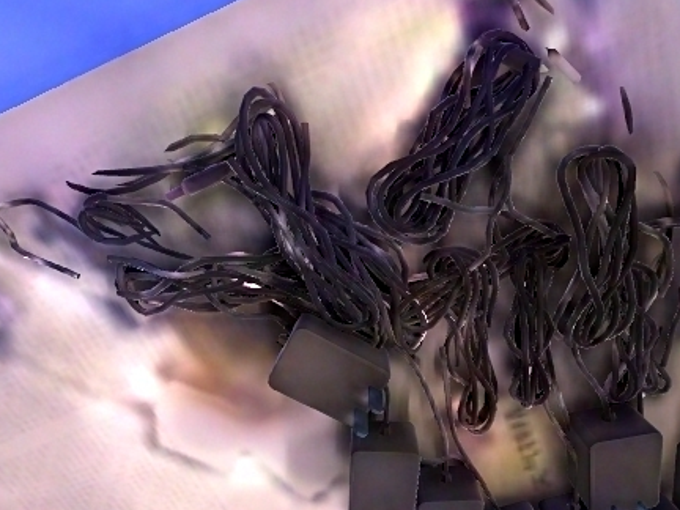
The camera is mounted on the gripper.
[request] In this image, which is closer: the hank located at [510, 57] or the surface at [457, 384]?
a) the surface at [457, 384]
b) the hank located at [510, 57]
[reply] b
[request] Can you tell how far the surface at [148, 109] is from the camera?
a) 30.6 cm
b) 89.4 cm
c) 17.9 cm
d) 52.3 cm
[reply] c
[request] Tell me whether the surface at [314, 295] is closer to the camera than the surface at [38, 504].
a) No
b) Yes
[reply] b
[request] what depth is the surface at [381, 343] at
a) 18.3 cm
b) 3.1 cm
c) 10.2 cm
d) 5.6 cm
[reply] a
